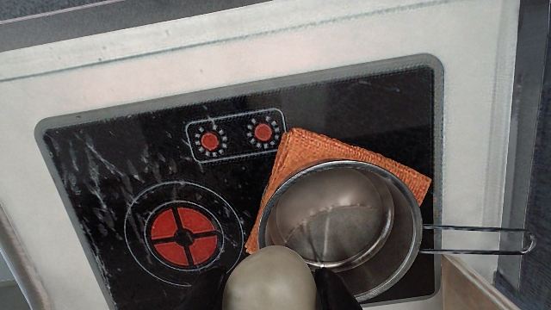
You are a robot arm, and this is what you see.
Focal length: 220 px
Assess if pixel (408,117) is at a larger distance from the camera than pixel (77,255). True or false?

False.

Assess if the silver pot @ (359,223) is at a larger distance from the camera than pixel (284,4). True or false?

True.

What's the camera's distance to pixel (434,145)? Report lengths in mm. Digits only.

155

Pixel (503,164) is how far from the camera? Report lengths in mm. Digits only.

163

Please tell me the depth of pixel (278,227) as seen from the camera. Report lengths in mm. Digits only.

164

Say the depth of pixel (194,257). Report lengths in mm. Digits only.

176

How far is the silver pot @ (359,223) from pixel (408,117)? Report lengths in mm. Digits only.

82

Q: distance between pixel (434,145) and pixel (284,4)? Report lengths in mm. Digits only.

137

